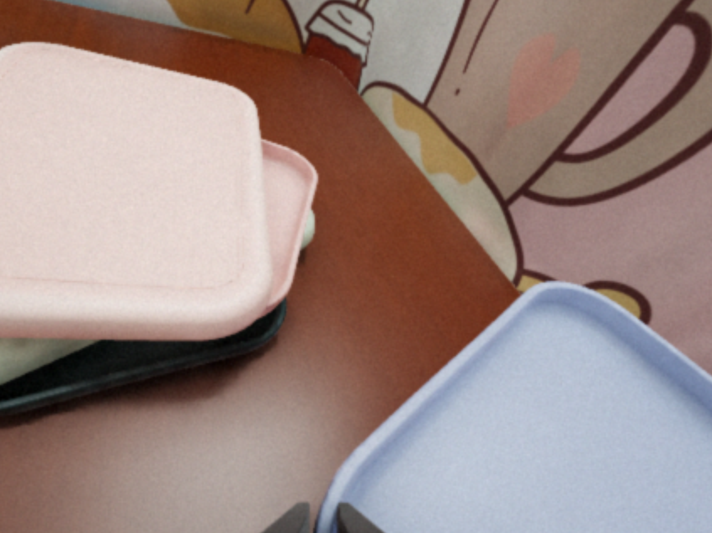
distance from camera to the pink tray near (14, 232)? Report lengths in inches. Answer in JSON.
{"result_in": 5.1}

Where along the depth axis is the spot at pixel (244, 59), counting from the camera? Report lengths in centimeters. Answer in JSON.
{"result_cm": 49.8}

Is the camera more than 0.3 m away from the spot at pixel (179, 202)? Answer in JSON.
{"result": false}

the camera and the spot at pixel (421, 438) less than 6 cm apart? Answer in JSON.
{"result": false}

